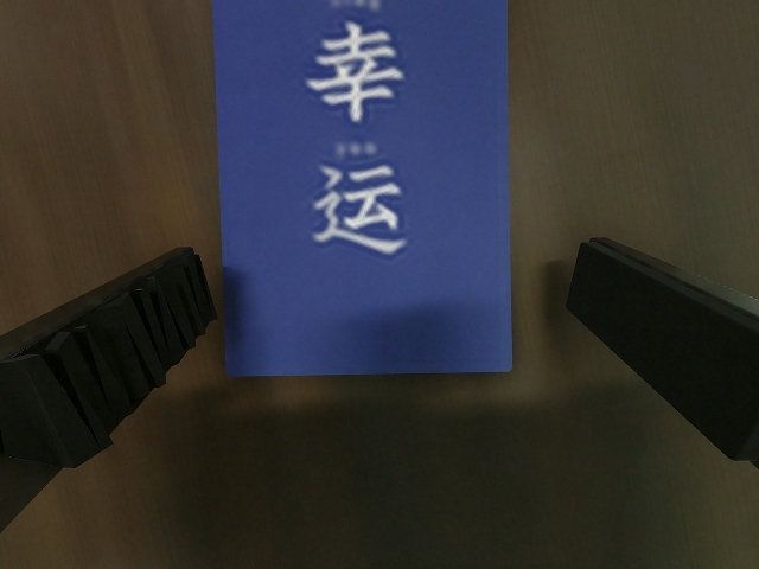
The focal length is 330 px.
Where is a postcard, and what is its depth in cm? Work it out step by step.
Pixel: (414, 229)
Endpoints: (219, 188), (508, 184)
Span in the image = √((508 - 219)² + (188 - 184)²) = 289 px
Actual span ≈ 9.3 cm
Distance from the camera = focal length × actual span / span in the image = 330 × 9.3 / 289 = 10.6 cm
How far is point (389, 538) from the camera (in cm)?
11.1
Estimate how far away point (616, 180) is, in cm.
10.5
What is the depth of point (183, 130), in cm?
10.6
